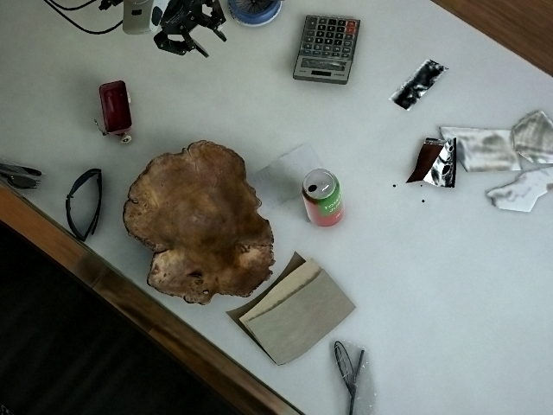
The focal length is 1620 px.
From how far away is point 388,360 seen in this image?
2740 mm

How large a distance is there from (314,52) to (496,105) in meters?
0.345

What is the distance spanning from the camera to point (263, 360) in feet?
9.082

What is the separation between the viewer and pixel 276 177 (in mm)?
2900

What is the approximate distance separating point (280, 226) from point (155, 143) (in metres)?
0.290

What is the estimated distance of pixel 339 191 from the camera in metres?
2.760

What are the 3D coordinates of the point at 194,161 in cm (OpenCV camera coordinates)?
(-14.5, -8.2, 289.1)

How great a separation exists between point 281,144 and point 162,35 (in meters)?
0.292

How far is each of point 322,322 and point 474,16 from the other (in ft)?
4.207

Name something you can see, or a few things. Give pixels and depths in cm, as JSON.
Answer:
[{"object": "calculator", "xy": [323, 59], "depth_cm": 296.5}, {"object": "clear plastic packet", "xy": [356, 391], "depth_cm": 271.8}, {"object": "brown wooden bowl", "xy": [201, 199], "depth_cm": 288.6}, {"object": "crumpled wrapper", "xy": [431, 159], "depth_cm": 286.0}, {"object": "white scrap", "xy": [543, 181], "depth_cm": 282.9}]

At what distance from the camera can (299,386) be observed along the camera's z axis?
107.95 inches

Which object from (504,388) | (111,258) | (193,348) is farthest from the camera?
(193,348)

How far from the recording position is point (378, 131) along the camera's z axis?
2.912 m

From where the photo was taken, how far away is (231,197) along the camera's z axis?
2.872 m

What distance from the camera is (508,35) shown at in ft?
12.420

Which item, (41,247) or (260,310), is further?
(41,247)

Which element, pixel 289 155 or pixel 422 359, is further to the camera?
pixel 289 155

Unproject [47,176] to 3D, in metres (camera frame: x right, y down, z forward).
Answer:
(-0.418, -0.056, 2.960)
